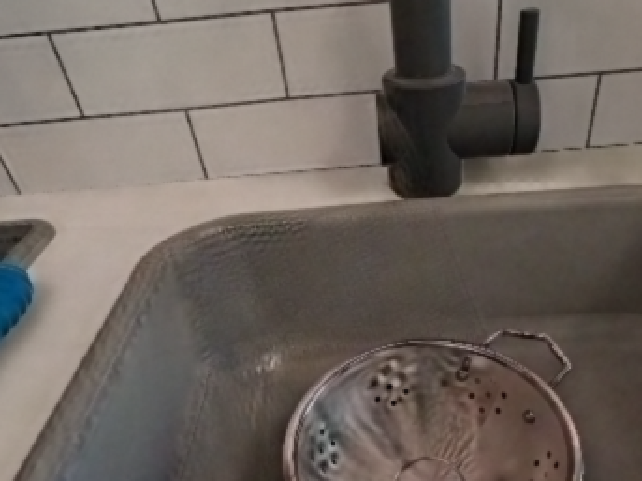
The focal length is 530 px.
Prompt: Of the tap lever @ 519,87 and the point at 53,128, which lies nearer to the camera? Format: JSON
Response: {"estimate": "tap lever @ 519,87"}

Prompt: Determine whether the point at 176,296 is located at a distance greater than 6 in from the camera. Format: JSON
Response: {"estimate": true}

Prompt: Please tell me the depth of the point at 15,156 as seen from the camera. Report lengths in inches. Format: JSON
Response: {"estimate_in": 11.6}

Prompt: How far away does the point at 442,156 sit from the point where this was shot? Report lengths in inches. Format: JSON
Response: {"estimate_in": 9.0}

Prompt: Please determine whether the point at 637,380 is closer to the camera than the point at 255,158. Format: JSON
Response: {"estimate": true}

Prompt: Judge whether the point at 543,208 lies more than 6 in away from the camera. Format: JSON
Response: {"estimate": true}

